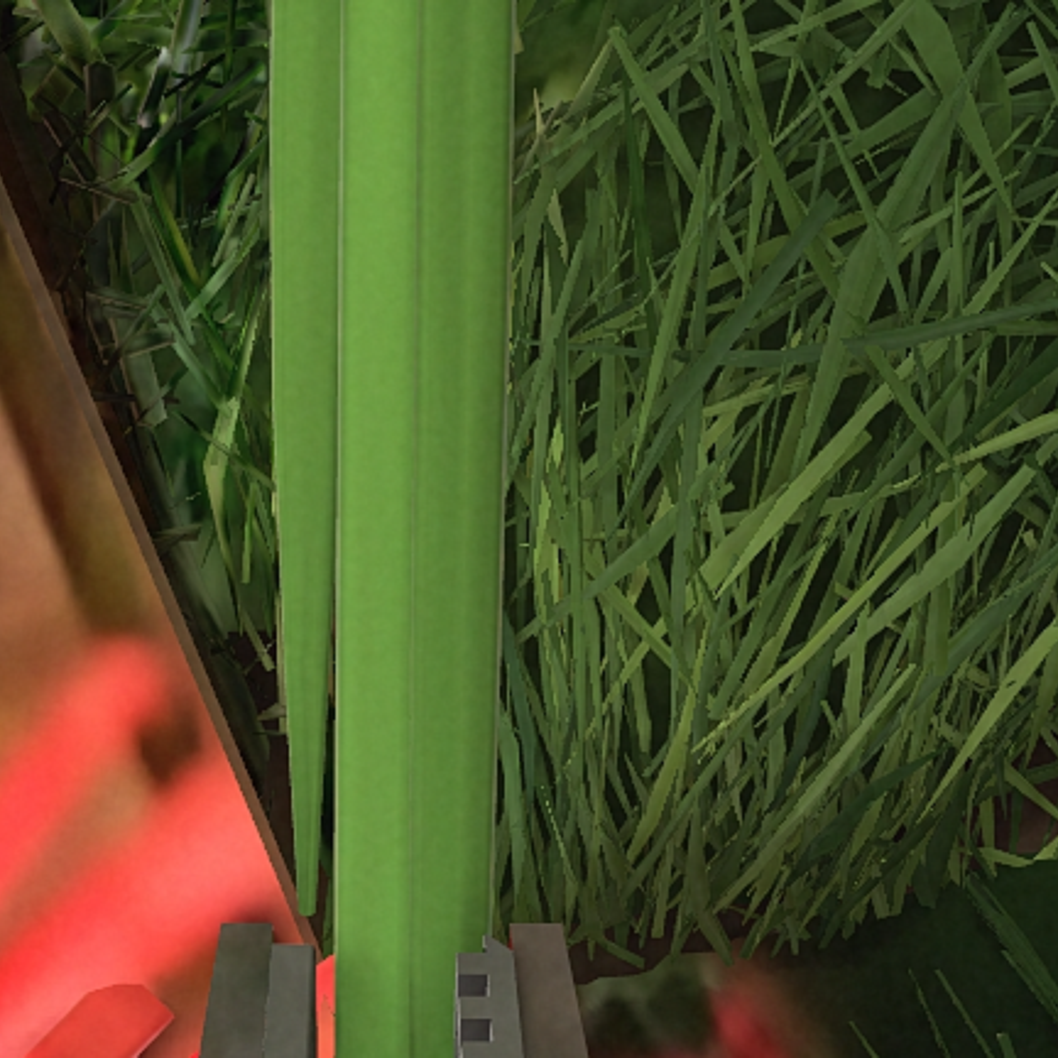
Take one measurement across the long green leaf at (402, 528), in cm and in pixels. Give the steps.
Real size ≈ 1.5 cm
Endpoints: (277, 526), (504, 530)
Size in pixels = √((504 − 277)² + (530 − 526)²) = 227 px
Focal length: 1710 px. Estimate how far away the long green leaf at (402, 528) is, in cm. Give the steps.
Distance = focal length × real size / size in pixels = 1710 × 1.5 / 227 = 11.3 cm
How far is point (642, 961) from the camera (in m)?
0.582
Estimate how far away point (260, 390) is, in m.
0.521
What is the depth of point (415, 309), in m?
0.110
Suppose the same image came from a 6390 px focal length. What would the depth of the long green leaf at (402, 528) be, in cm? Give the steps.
Distance = focal length × real size / size in pixels = 6390 × 1.5 / 227 = 42.2 cm
